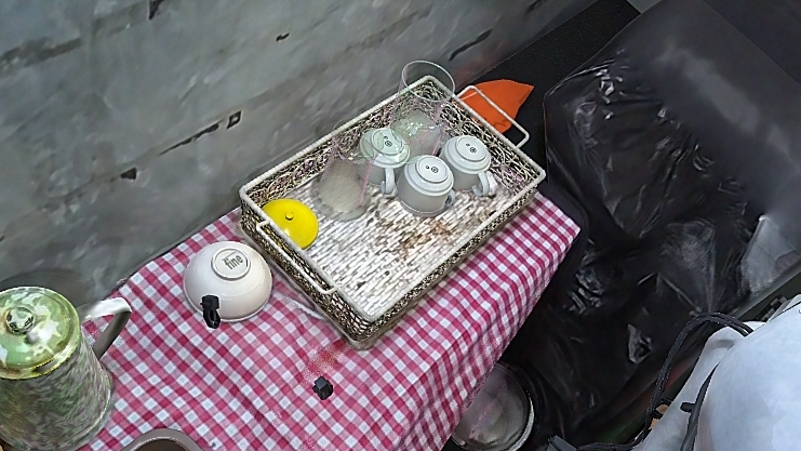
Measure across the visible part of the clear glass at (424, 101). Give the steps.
Actual size ≈ 15.2 cm
Edges: (404, 165), (437, 64)
Size in the image = √((437 − 404)² + (165 − 64)²) = 106 px
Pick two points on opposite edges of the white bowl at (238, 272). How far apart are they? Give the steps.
Actual size ≈ 11.0 cm
Edges: (187, 266), (270, 293)
Size in the image = √((270 − 187)² + (293 − 266)²) = 87 px
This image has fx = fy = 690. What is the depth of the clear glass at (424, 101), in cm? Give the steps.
Distance from the camera = focal length × actual size / size in the image = 690 × 15.2 / 106 = 98.9 cm
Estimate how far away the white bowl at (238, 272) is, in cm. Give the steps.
Distance from the camera = focal length × actual size / size in the image = 690 × 11.0 / 87 = 87.2 cm
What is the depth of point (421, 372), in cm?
90.9
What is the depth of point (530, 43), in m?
1.54
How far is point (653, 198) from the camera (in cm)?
109.9
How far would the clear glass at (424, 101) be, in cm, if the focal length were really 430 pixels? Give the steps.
Distance from the camera = focal length × actual size / size in the image = 430 × 15.2 / 106 = 61.7 cm
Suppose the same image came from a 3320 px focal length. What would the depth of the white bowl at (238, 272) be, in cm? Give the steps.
Distance from the camera = focal length × actual size / size in the image = 3320 × 11.0 / 87 = 419.8 cm
